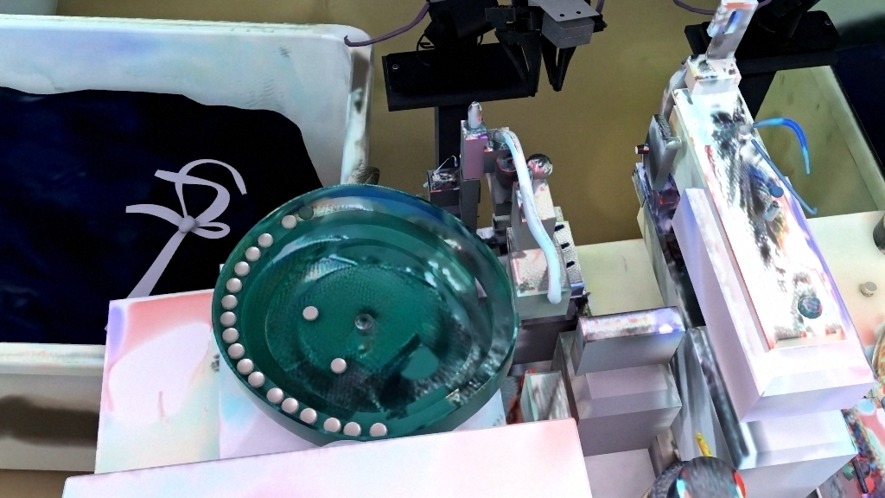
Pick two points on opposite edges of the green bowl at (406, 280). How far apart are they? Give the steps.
Physical size: about 29.2 cm
Opposite edges: (213, 329), (511, 294)
Size in the image = sqrt((511 - 213)^2 + (329 - 294)^2) = 300 px
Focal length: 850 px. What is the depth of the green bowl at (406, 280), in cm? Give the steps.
Distance = focal length * physical size / size in the image = 850 * 29.2 / 300 = 82.7 cm
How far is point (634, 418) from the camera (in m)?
0.871
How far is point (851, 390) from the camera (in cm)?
72.9
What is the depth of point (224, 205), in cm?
150.2
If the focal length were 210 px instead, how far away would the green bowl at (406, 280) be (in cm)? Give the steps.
Distance = focal length * physical size / size in the image = 210 * 29.2 / 300 = 20.4 cm
